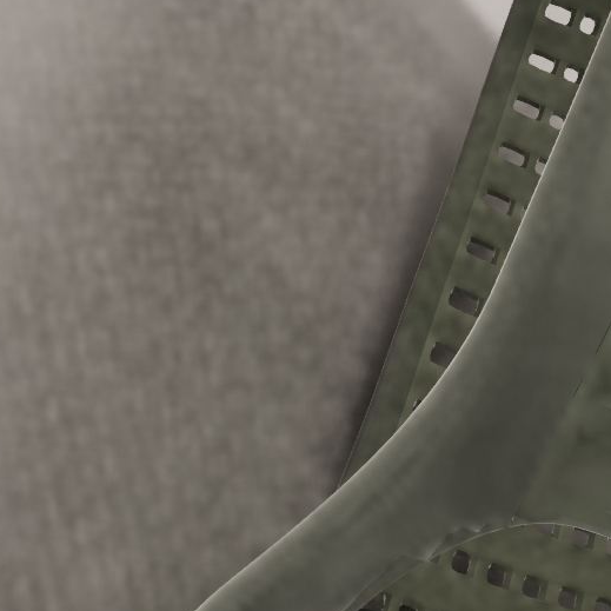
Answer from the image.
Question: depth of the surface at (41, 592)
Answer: Somewhere near 16.4 cm.

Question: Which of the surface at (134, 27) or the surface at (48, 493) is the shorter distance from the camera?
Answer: The surface at (48, 493) is nearer the lens.

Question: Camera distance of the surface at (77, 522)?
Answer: Depth: 17.2 cm.

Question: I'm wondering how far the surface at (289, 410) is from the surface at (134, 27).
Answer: ~6.3 cm

